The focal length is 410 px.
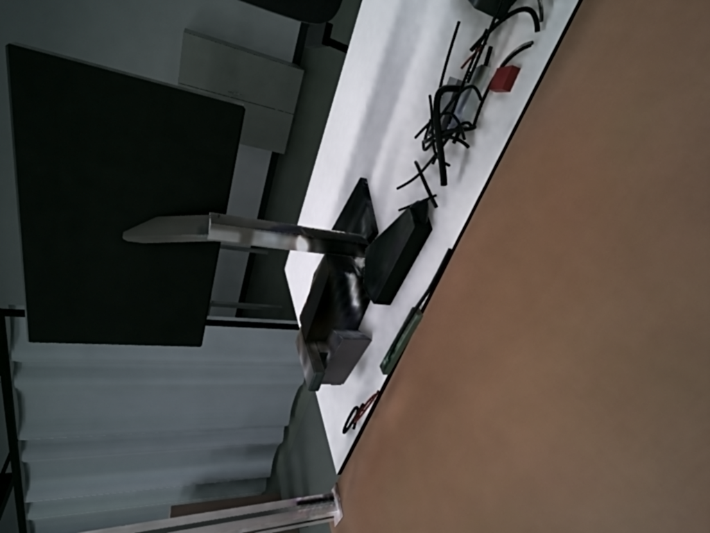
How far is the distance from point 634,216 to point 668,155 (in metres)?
0.055

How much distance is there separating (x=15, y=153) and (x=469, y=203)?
0.662 m

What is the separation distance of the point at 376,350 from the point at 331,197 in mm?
479

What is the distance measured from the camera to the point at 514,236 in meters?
0.486

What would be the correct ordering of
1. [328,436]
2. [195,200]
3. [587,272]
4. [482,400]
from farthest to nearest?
1. [328,436]
2. [195,200]
3. [482,400]
4. [587,272]

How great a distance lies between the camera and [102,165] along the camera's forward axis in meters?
0.641

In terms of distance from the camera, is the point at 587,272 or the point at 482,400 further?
the point at 482,400

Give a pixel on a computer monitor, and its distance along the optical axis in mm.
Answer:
(146,164), 660 mm

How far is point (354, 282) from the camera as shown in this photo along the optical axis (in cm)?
77.2

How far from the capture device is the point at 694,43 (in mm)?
334

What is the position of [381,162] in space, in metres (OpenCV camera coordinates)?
(0.055, -0.212, 0.836)

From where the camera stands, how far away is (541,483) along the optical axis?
0.417m

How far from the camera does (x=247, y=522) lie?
76.1cm

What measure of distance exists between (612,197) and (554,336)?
0.147 m

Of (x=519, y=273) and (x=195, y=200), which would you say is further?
(x=195, y=200)

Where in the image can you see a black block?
(387, 274)

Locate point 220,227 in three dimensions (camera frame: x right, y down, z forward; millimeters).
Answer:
(-226, -65, 688)

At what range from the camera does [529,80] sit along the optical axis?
49.6 cm

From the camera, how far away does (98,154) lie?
0.631 m
